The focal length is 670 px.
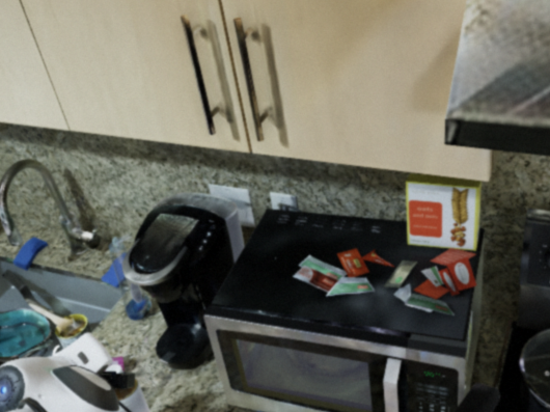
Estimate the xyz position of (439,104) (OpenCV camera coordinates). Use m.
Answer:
(0.231, -0.143, 0.940)

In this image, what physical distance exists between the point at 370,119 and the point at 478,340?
0.711 meters

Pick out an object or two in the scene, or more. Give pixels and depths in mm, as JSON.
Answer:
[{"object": "black coffee maker", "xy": [162, 256], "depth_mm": 1408}]

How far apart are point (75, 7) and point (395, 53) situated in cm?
55.0

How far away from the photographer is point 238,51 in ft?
3.393

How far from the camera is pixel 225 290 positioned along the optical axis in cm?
130.9

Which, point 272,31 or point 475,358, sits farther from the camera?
point 475,358

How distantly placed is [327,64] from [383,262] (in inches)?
18.44

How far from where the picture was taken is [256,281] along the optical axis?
1.315 metres

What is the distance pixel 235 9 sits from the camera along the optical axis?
0.992 meters

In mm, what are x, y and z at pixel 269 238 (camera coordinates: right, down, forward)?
(-12, 67, 1419)

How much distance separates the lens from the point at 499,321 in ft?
4.983

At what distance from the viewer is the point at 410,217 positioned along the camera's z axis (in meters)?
1.294

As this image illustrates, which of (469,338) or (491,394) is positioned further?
(469,338)

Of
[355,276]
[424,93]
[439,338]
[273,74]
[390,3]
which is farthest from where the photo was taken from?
[355,276]

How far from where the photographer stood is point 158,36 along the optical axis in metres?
1.085

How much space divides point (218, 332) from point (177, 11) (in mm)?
593

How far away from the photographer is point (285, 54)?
1000 mm
